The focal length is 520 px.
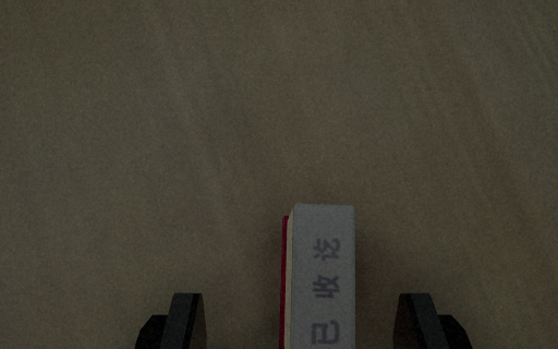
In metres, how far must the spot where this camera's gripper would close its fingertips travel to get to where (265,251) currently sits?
0.04

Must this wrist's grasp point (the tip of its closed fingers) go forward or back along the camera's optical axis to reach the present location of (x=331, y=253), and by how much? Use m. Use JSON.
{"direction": "back", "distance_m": 0.028}

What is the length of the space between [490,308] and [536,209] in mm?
36

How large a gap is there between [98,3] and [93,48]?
18mm

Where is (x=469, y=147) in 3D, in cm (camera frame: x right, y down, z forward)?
(6.5, -0.9, 18.0)

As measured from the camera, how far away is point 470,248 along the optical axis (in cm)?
17.3

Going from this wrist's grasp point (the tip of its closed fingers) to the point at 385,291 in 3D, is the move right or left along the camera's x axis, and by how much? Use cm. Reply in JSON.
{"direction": "right", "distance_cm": 2.9}

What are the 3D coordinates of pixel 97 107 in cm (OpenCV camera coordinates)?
(-6.4, -2.3, 18.4)

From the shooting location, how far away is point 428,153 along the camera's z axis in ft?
0.59

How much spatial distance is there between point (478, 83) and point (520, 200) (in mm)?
43

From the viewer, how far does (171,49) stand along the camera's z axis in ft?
0.62

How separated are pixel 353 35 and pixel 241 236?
0.08m

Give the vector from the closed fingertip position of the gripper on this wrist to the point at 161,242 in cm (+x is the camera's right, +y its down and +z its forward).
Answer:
(-4.5, -1.7, 3.8)

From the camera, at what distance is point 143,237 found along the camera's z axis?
174 millimetres

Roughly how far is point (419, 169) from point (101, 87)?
114 mm

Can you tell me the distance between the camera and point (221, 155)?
0.590 ft

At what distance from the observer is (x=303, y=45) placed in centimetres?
18.8

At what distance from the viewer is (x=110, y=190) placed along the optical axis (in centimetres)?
17.8

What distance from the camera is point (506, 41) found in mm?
188

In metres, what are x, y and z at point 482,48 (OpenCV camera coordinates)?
(0.073, -0.045, 0.187)

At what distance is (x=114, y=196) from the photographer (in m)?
0.18

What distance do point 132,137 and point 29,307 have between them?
0.06m
